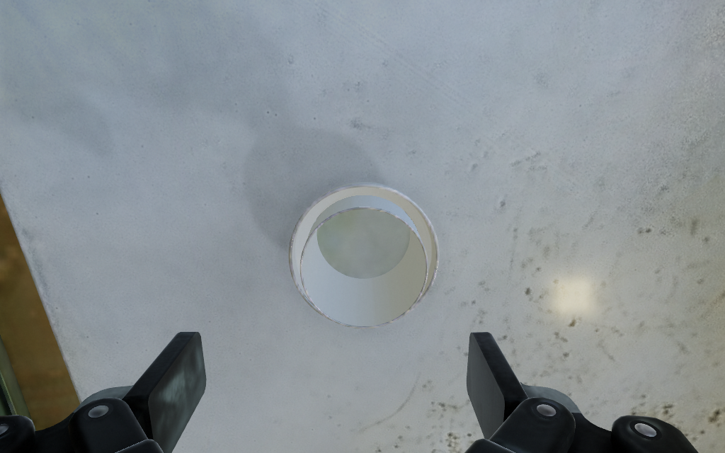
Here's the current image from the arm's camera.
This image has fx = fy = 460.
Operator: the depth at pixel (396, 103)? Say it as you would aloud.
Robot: two hundred forty-nine millimetres
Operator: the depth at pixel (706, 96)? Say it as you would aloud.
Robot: two hundred forty-seven millimetres
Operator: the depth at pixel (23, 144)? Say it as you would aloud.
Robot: two hundred fifty-one millimetres
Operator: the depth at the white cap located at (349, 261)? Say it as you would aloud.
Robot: two hundred seventy millimetres
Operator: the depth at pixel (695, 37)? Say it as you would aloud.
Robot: two hundred thirty-nine millimetres
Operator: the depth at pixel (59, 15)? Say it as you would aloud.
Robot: two hundred thirty-five millimetres
